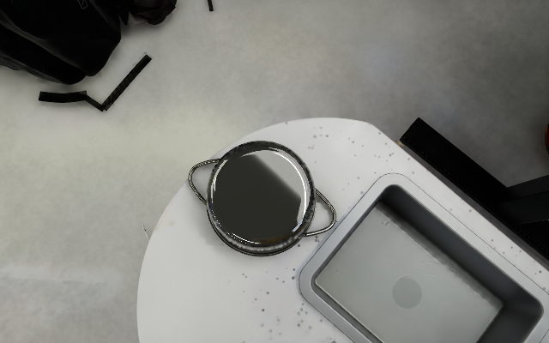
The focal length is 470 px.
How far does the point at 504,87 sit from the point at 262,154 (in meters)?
0.928

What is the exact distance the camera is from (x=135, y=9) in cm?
113.8

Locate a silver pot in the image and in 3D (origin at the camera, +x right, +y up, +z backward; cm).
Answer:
(259,202), at (-1.6, -3.3, -49.4)

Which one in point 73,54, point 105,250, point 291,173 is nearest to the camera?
point 291,173

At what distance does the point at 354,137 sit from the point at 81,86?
849 mm

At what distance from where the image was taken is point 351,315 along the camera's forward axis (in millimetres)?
598

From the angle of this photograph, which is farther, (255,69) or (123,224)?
(255,69)

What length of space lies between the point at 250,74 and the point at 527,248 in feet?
2.579

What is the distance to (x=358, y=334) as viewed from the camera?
0.528 m

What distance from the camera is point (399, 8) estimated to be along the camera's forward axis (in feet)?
4.024

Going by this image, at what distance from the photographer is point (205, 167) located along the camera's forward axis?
563mm

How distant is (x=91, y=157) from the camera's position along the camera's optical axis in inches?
44.87

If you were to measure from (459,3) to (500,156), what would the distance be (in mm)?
415

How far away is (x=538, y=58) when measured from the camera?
1.207m

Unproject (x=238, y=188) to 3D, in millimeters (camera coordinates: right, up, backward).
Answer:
(-38, -18, -496)

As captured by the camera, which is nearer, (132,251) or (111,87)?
(132,251)

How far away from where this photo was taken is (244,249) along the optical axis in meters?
0.538

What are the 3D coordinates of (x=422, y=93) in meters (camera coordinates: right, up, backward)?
(0.370, 0.196, -1.184)
